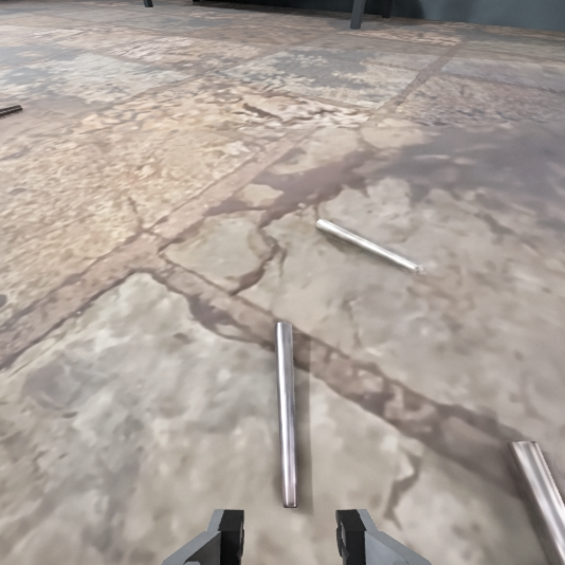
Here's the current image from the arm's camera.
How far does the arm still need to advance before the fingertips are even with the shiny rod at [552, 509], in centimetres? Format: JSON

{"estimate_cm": 5.6}

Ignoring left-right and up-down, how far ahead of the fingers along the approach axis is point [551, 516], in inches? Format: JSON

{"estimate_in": 2.2}

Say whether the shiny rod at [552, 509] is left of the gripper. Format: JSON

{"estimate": false}

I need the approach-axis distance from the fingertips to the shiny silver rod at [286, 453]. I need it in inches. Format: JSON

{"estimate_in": 3.0}

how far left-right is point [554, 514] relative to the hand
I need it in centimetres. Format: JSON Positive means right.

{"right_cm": 18.6}

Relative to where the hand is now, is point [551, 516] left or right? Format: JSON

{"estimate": "right"}

